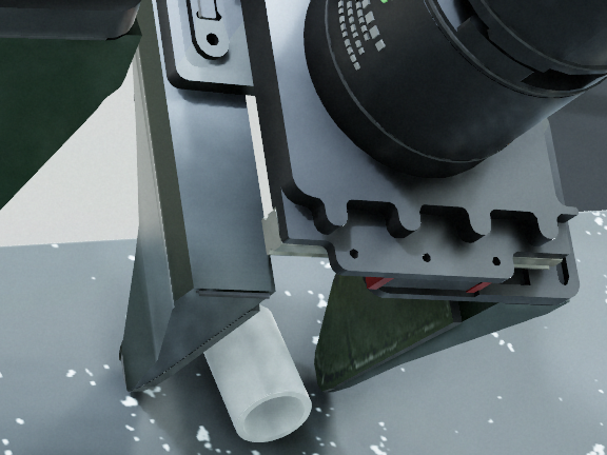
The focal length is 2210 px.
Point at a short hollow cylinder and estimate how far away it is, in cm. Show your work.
Location: (242, 366)
Opposite edges: (220, 393), (292, 361)
Apparent size = sqrt((292 - 220)^2 + (393 - 361)^2) = 79 px
Real size ≈ 2.1 cm
Distance from the camera = focal length * real size / apparent size = 2210 * 2.1 / 79 = 58.7 cm
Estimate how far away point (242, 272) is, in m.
0.51
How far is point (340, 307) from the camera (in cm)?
59.5
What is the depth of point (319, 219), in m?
0.50
